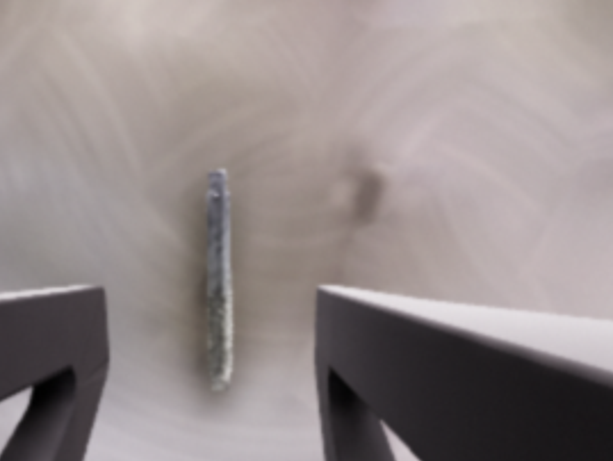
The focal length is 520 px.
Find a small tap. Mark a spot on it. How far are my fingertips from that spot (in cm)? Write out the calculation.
Where the fingertips would meet: at (211, 327), depth ≈ 8.3 cm
Small tap: at (222, 284), depth ≈ 11.4 cm
Forward = object depth - fingertip depth = 11.4 - 8.3 = 3.1 cm
Right of the fingertips ≈ 0.0 cm
Down from the fingertips ≈ 0.0 cm
Distance = √(forward² + right² + down²) = √(3.1² + 0.0² + 0.0²) = 3.1 cm
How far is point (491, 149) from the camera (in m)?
0.115
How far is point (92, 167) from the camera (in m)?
0.115
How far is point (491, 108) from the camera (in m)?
0.114
